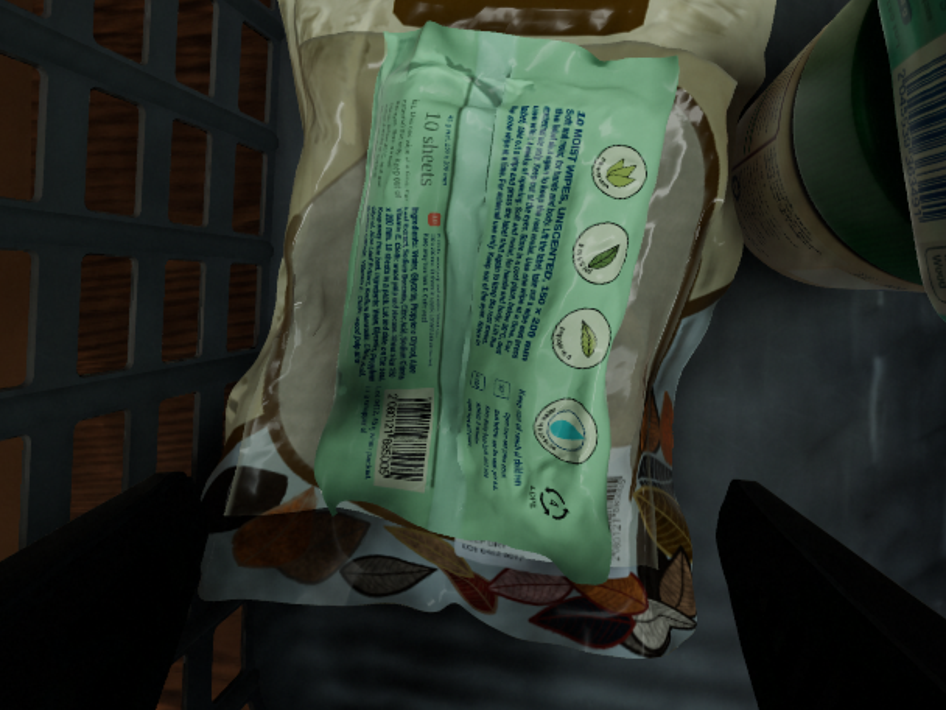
The gripper, to aim squarely at point (571,653), must move in the image down.
Counting only the direction the gripper points, point (571,653) is ahead of the jaw tips by 39 millimetres.
